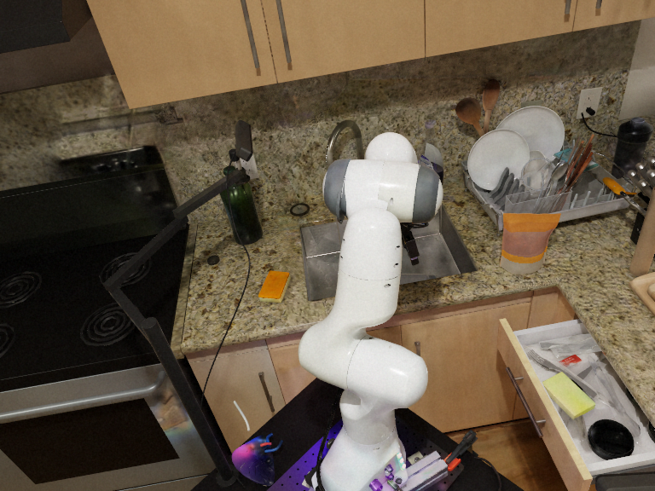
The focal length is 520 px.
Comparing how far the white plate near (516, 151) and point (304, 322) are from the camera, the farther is the white plate near (516, 151).
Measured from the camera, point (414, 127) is 5.9 feet away.
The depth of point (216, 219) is 6.4 feet.
